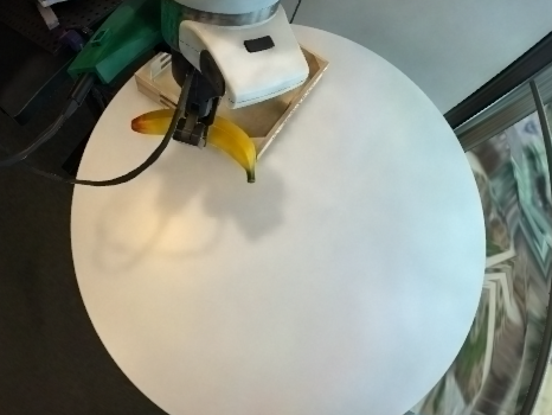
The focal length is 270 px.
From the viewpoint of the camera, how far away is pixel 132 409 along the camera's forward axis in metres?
0.872

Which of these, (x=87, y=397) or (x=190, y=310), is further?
(x=87, y=397)

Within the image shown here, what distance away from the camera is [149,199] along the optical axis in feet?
1.386

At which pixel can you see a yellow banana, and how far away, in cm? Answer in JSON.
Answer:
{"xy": [241, 149], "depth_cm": 33.9}

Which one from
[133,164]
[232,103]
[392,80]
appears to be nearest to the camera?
[232,103]

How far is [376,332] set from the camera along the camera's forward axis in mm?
473

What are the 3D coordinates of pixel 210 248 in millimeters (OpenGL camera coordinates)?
(-106, -67, -432)

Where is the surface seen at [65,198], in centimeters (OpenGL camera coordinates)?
(-97.8, 2.6, -101.1)

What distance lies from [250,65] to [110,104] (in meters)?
0.433

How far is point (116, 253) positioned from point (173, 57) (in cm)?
32.7

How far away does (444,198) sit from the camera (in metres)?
0.610

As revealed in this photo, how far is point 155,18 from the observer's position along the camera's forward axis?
0.558 feet

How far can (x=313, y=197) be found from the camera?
0.505m

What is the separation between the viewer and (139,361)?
1.159ft

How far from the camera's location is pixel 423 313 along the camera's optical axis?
51.2 cm

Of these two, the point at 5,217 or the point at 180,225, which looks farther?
the point at 5,217

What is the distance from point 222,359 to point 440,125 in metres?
0.805

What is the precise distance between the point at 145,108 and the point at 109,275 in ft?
1.017
